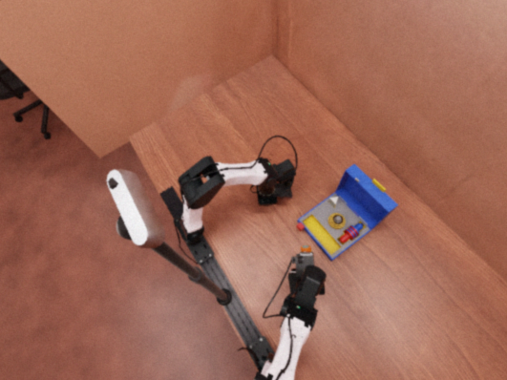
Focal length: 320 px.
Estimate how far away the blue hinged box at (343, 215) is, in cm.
109.8
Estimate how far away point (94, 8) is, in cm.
98.8
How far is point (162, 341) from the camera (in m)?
1.761
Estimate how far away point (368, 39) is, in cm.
98.0
